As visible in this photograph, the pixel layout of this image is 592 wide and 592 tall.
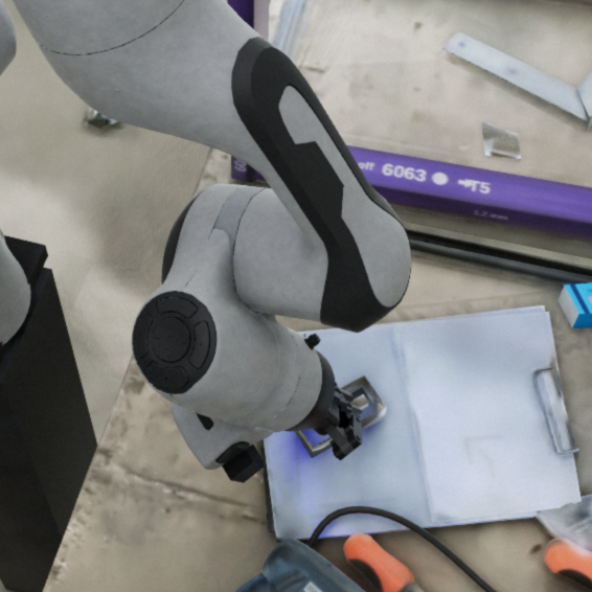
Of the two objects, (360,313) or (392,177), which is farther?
(392,177)

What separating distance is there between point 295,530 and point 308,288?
35.7 cm

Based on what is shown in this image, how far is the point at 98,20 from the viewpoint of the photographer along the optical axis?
66.2cm

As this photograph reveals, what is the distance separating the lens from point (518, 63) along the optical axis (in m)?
1.417

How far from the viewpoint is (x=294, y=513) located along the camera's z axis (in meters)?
1.126

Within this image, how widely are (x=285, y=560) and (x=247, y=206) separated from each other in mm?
348

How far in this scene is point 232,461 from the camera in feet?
3.231

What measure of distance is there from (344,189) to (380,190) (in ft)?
1.671

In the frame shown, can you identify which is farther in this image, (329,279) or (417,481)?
(417,481)

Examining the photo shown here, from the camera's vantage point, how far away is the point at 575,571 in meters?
1.090

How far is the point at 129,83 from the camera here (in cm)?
69.9

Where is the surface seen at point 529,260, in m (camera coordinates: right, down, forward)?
(0.255, -0.038, 1.284)

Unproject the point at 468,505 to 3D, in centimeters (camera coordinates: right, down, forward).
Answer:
(16.4, 19.9, 113.2)

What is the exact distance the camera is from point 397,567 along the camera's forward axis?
108.0cm

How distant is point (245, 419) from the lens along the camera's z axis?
922 millimetres

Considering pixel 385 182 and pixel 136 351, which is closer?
pixel 136 351

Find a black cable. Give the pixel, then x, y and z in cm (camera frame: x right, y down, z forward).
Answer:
[360, 509], at (6.0, 19.8, 110.4)

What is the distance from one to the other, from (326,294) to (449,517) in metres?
0.378
